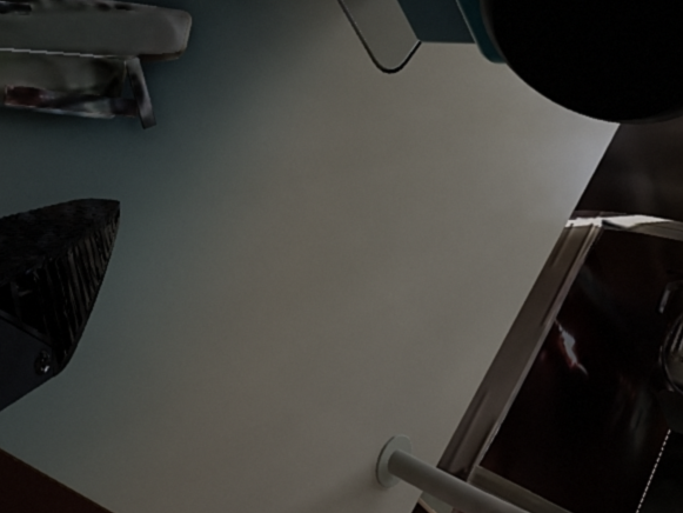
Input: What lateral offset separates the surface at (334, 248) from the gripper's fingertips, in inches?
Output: 1.0 to the right
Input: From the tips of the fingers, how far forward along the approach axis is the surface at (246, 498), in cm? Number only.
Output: 15.8
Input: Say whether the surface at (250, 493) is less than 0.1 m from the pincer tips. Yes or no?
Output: no
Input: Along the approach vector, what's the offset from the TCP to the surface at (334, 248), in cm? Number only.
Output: 20.2
